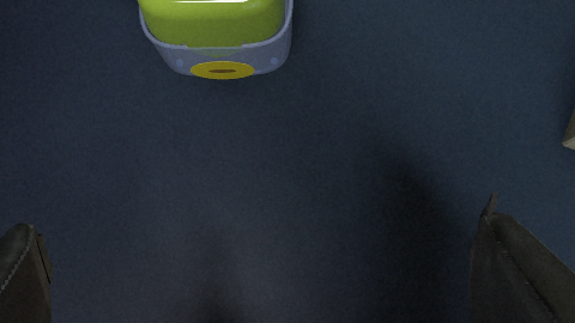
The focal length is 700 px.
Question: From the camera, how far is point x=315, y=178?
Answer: Close to 9.0 inches.

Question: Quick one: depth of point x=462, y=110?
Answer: The depth is 9.1 inches.

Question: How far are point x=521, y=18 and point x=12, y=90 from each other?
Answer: Straight line: 6.9 inches.

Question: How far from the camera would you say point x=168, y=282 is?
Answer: Its depth is about 8.8 inches.

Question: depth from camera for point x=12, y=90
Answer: Maybe 9.4 inches.

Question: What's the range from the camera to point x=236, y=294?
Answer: Depth: 8.7 inches.

